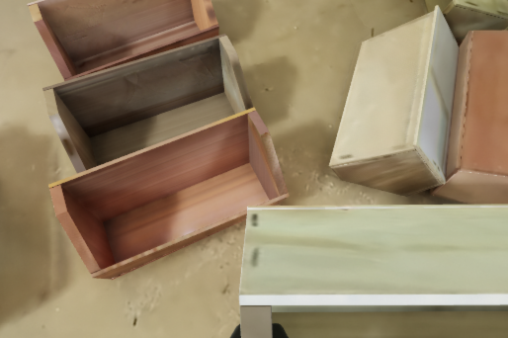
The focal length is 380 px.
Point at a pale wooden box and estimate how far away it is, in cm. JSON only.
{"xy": [399, 111], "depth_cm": 24.2}
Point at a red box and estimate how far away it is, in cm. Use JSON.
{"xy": [487, 111], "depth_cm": 24.5}
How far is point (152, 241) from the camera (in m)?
0.252
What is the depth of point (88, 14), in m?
0.290
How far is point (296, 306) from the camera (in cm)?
13.6
